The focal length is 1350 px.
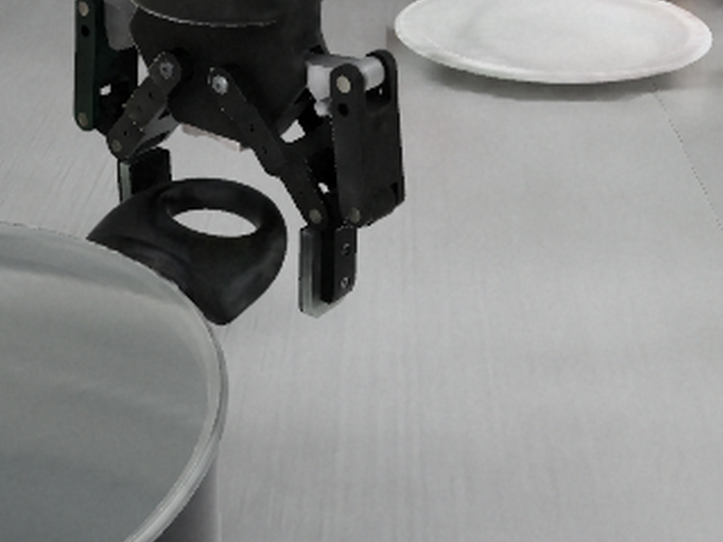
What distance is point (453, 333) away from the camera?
0.66 metres

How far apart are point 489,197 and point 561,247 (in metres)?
0.07

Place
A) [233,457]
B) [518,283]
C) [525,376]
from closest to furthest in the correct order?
[233,457]
[525,376]
[518,283]

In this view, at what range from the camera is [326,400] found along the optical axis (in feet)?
1.98

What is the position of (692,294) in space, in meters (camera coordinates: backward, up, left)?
(-0.690, -0.012, -0.170)

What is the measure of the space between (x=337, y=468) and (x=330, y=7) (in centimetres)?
60.7

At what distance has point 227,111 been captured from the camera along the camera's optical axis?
1.584 ft

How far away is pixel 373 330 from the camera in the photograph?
65.6 cm

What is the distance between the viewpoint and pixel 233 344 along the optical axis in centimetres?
64.4

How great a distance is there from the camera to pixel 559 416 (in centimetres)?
59.4

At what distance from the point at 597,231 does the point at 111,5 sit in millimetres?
336

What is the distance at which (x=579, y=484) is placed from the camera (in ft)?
1.81

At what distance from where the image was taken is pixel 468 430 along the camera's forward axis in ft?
1.92

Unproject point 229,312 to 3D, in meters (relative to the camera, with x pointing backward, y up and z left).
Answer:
(-0.492, -0.015, 0.047)

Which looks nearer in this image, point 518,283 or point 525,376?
point 525,376

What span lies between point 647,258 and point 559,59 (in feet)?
0.99

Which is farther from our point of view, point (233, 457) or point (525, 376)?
point (525, 376)
